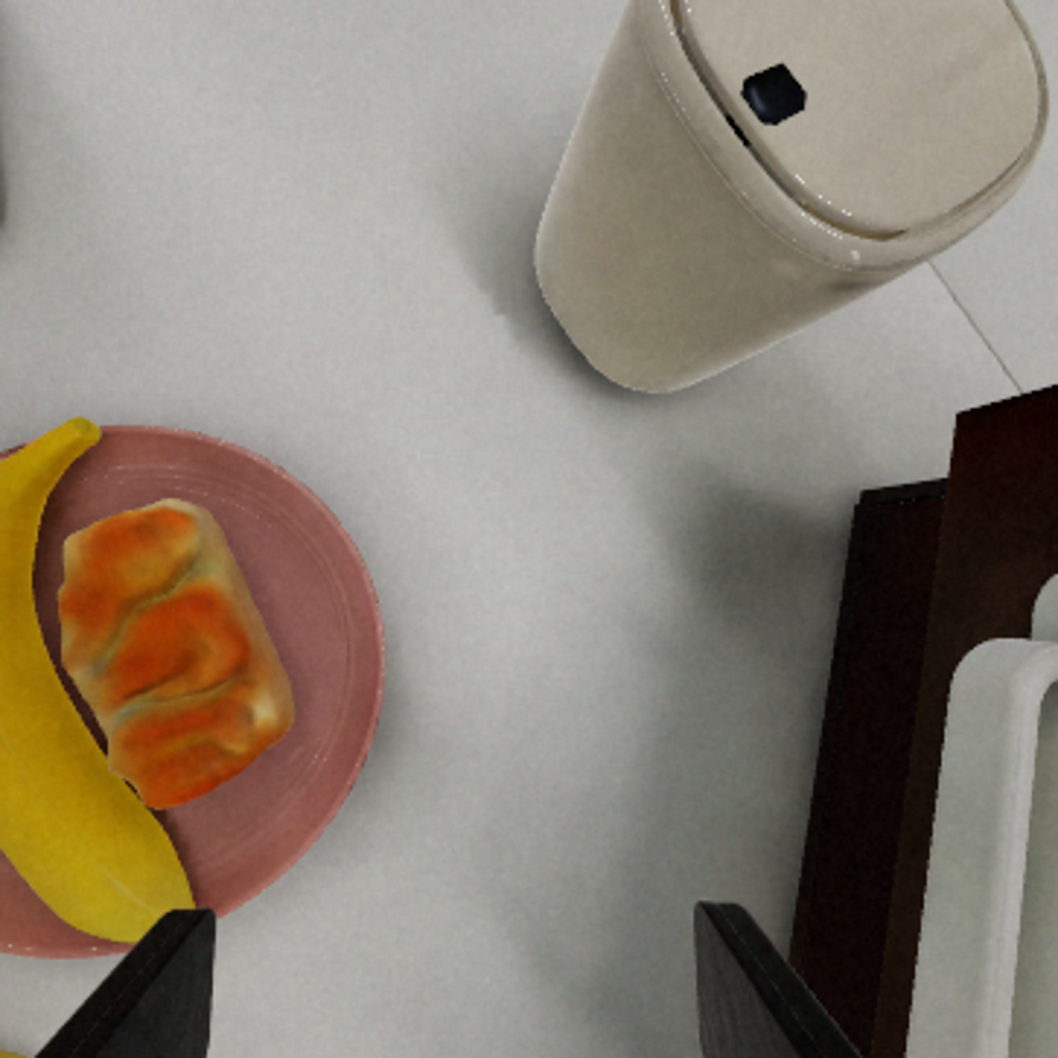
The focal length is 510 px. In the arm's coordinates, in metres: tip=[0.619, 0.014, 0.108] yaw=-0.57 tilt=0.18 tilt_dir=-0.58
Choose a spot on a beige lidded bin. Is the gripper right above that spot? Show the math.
Beige lidded bin: pixel (837, 132)
Going straight down, the gripper lands at: (408, 687)
Error right in the image ≈ 0.113 m
Error up in the image ≈ 0.181 m
Image right, in the arm's axes = (cos(yaw), sin(yaw)) = (cos(-0.57), sin(-0.57)) = (0.842, -0.540)
Image up, in the arm's axes = (-sin(yaw), cos(yaw)) = (0.540, 0.842)
Move = error right × image right + error up × image up = 0.113 × (0.842, -0.540) + 0.181 × (0.540, 0.842) = (0.193, 0.091) m
New position = tip + move = (0.619, 0.014) + (0.193, 0.091) = (0.812, 0.105) m
Distance to move = √(0.193² + 0.091²) = 0.213 m
Lined up (within 0.02 m)? 0.213 ≥ 0.02, so no
